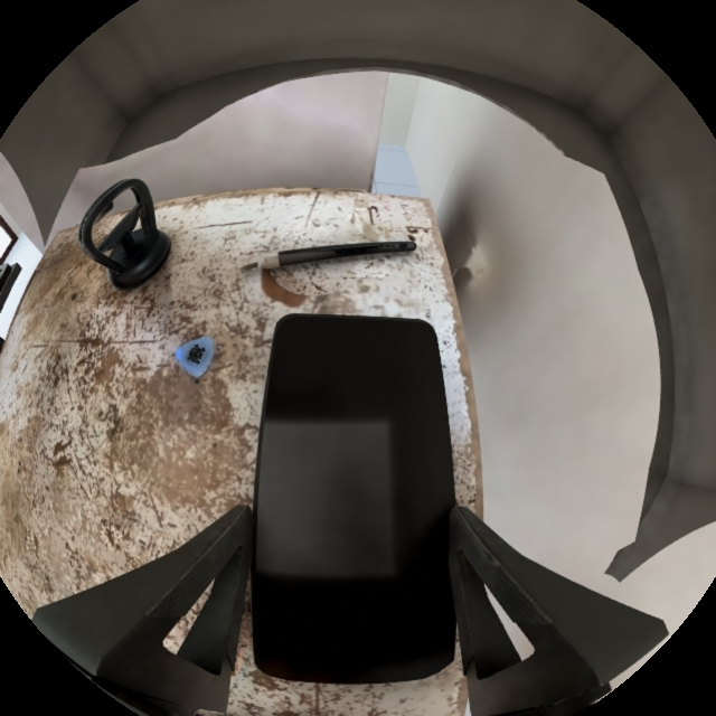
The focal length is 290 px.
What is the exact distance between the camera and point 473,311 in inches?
33.28

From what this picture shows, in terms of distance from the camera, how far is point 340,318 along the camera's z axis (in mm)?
123

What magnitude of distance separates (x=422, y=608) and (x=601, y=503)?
18.71 inches

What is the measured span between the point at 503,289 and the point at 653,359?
1.497ft

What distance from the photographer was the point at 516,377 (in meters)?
0.620

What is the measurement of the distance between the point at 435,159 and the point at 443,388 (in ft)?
4.485

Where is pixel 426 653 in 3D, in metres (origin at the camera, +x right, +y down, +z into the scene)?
(0.025, 0.109, 0.064)

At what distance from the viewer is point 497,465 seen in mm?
669

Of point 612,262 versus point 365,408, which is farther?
point 612,262

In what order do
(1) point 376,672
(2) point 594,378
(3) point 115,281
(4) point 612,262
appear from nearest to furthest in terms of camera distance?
1. (1) point 376,672
2. (3) point 115,281
3. (4) point 612,262
4. (2) point 594,378

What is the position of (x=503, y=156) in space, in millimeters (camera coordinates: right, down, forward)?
(394, -545, 577)

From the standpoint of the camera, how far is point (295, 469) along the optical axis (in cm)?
9.5

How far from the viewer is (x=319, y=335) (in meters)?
0.119

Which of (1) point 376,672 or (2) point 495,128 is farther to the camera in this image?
(2) point 495,128

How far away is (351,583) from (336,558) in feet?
0.036

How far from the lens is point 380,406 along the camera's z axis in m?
0.107

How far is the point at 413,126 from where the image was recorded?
135.1 centimetres
